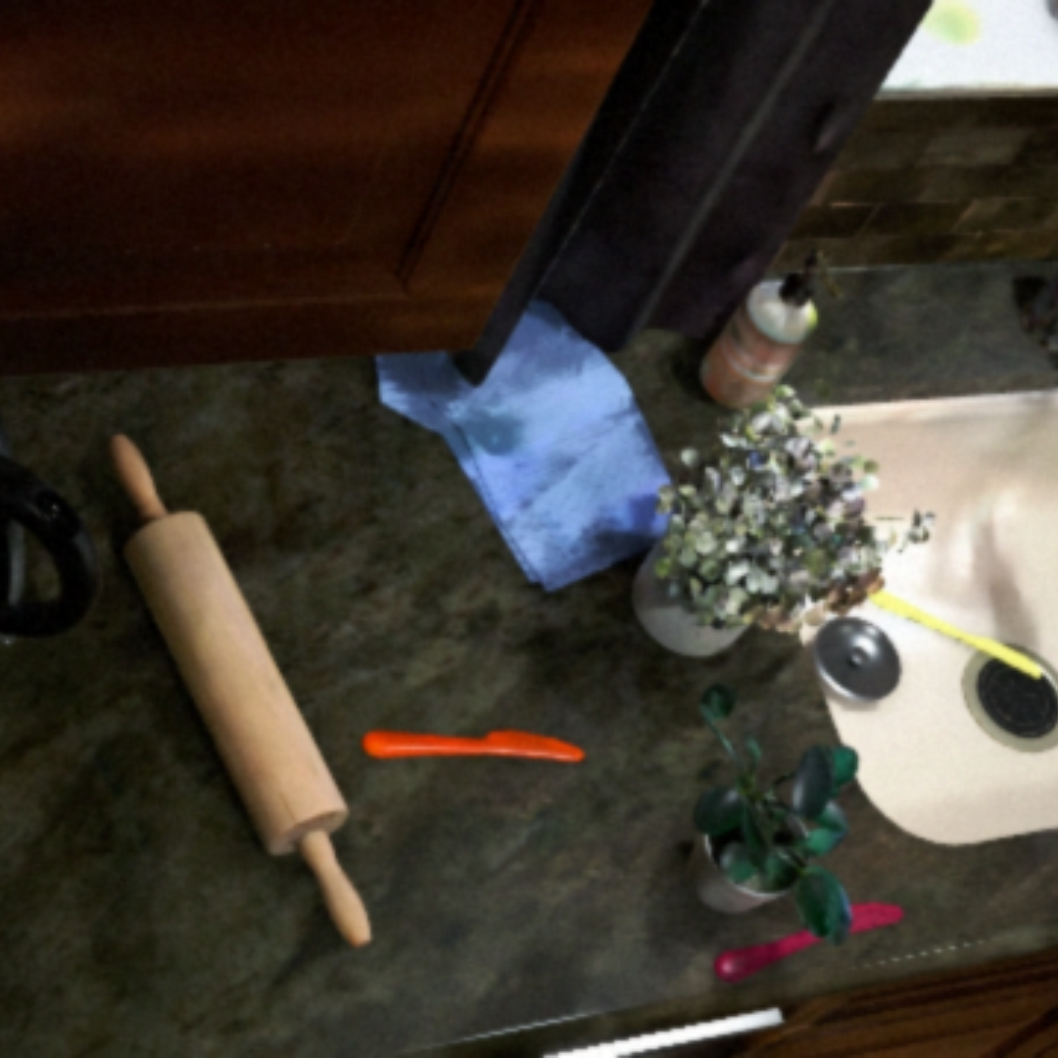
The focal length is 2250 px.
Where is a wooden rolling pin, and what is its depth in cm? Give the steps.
Pixel: (265, 771)
Endpoints: (111, 438), (365, 945)
Span in pixels = sqrt((365 - 111)^2 + (945 - 438)^2) = 567 px
Physical span ≈ 42.4 cm
Distance from the camera = focal length * physical span / span in pixels = 2250 * 42.4 / 567 = 168.3 cm
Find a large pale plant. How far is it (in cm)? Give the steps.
Pixel: (712, 536)
Endpoints: (655, 544), (878, 486)
Span in pixels = sqrt((878 - 655)^2 + (544 - 486)^2) = 230 px
Physical span ≈ 17.4 cm
Distance from the camera = focal length * physical span / span in pixels = 2250 * 17.4 / 230 = 170.2 cm
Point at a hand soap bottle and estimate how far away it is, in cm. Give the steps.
Pixel: (792, 318)
Endpoints: (741, 304), (801, 349)
Span in pixels = sqrt((801 - 741)^2 + (349 - 304)^2) = 75 px
Physical span ≈ 6.2 cm
Distance from the camera = focal length * physical span / span in pixels = 2250 * 6.2 / 75 = 186.0 cm
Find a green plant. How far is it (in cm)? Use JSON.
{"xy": [736, 871], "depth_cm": 159.5}
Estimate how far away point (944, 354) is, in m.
2.021
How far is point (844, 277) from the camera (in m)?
2.035
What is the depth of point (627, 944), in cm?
162.9
